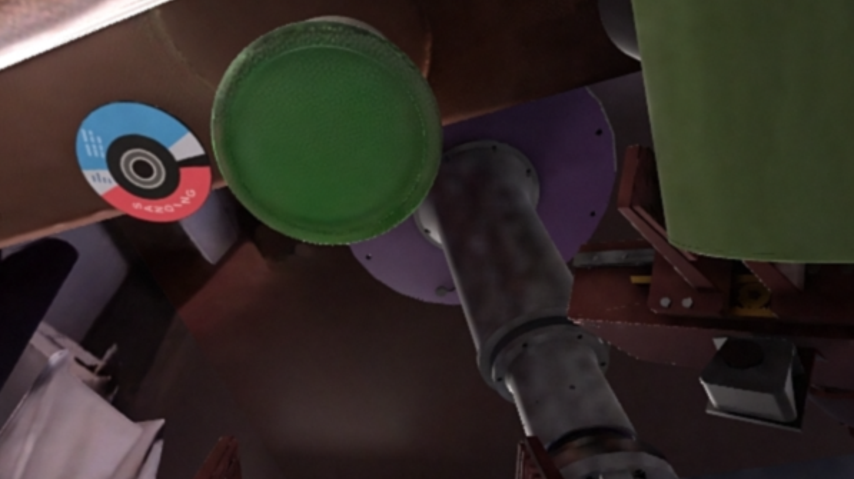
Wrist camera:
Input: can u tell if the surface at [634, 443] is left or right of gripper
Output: Right, no doubt.
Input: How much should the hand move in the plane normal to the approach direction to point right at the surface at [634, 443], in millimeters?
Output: Move 219 millimeters right and 142 millimeters down.
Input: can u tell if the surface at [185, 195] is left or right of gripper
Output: Left, no doubt.
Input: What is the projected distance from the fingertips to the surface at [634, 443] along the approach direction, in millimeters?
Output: Looks like 203 millimeters.
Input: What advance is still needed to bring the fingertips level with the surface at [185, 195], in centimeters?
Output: Approx. 20.0 centimeters.
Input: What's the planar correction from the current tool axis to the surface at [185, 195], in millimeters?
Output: It's 147 millimeters left and 72 millimeters up in the gripper's frame.
